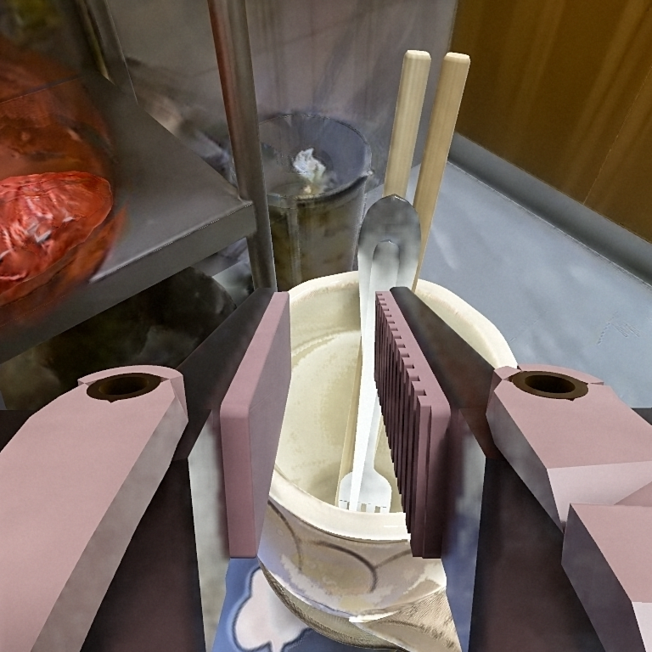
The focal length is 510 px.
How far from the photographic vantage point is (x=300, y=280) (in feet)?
3.168

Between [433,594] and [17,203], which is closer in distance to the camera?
[433,594]

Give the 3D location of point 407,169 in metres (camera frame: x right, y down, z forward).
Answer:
(0.023, -0.043, 0.141)

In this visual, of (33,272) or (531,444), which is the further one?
(33,272)

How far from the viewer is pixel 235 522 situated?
5.7cm

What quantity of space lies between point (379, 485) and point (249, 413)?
187mm

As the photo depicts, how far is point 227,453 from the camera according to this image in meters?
0.055

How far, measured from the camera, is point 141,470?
3.3 centimetres

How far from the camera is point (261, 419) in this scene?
0.063m

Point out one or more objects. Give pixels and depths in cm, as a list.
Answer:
- wooden chopstick [413, 89]: 12.8 cm
- silver utensil [381, 269]: 15.3 cm

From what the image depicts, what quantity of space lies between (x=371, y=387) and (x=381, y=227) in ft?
0.185

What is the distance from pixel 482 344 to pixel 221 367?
0.364 feet

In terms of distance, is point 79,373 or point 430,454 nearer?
point 430,454

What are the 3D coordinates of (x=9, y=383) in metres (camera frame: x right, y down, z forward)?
(-0.420, 0.076, 0.678)

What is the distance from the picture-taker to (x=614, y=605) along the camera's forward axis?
23 mm

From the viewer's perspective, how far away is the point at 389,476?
10.38 inches

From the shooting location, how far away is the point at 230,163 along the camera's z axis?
84.8cm

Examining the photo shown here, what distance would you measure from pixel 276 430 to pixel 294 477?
181 millimetres
